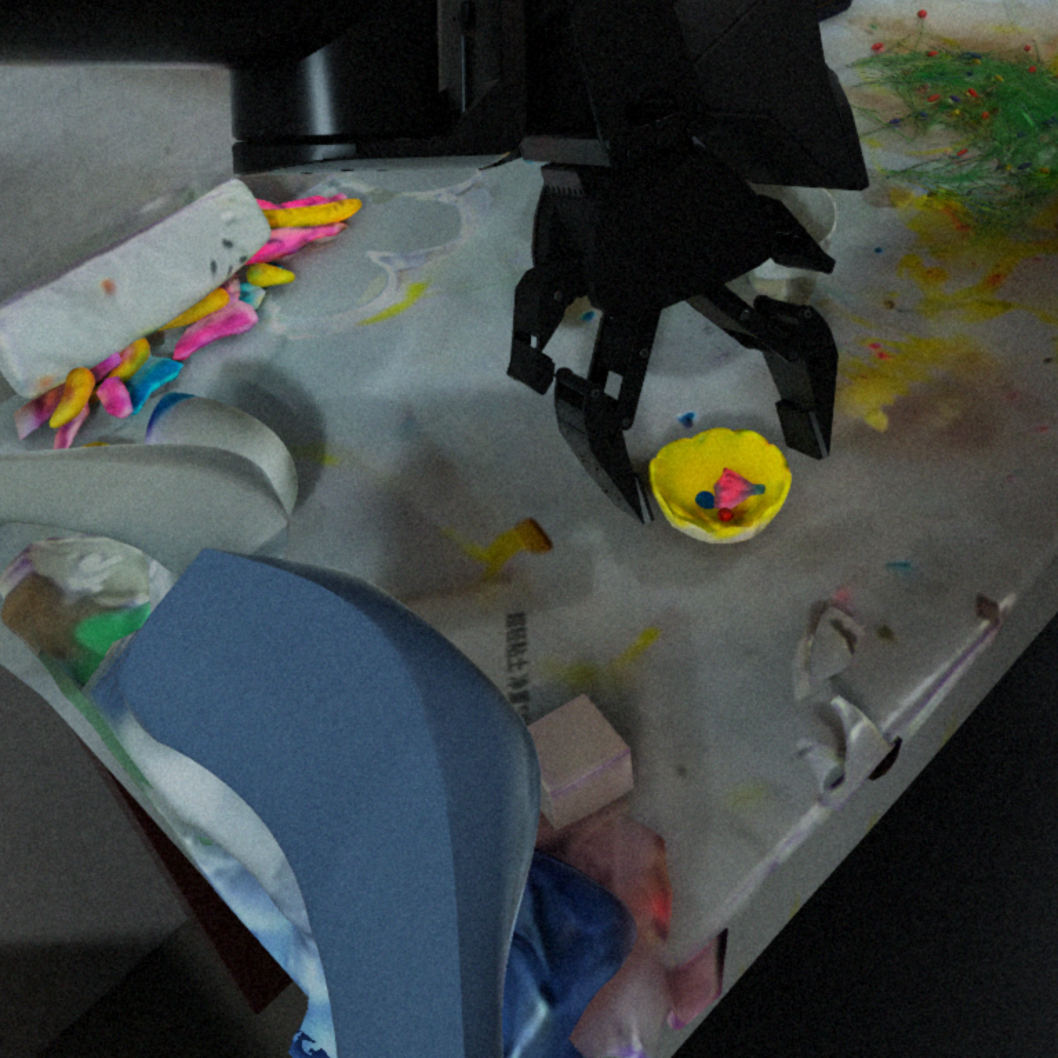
Prompt: Could you tell me the width of the scalloped bowl @ 709,458?
Response: around 5.7 centimeters

Prompt: How far is the white elongated block @ 120,304 located from the scalloped bowl @ 709,458?
Response: around 29.7 centimeters

Prompt: Find the depth of the white elongated block @ 120,304.
Response: around 70.4 centimeters

